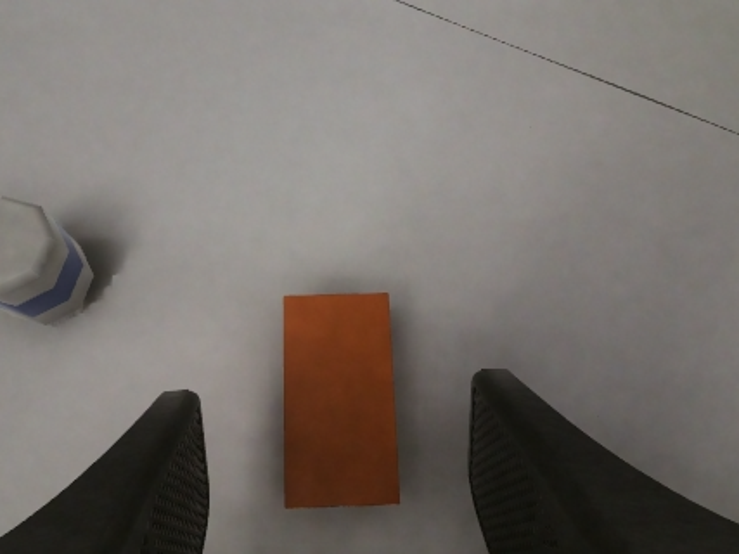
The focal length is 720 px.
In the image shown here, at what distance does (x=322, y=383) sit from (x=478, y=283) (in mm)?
55

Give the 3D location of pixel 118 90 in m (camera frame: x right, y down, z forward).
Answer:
(-0.071, -0.053, 0.202)

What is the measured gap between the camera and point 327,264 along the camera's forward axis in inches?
7.42

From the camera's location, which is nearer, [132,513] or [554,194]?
[132,513]

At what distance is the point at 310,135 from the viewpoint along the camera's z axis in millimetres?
200

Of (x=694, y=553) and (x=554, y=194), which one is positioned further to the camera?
(x=554, y=194)

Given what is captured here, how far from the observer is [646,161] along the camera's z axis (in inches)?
7.96

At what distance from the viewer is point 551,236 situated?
19.4 cm

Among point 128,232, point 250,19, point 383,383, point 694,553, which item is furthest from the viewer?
point 250,19

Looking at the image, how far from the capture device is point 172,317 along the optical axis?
0.18m

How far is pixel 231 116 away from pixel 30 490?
0.358ft

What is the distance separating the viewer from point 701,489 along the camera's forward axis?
175 millimetres

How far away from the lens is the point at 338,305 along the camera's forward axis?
0.16 meters

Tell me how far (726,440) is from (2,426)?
0.18 metres

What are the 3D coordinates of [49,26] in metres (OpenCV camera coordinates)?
(-0.093, -0.073, 0.207)

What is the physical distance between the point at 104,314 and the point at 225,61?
0.08 metres

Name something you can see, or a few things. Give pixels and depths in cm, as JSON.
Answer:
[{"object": "clip", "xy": [319, 461], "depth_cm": 15.1}, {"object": "canister", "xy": [35, 260], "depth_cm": 15.4}]

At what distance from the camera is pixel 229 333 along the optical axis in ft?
0.60
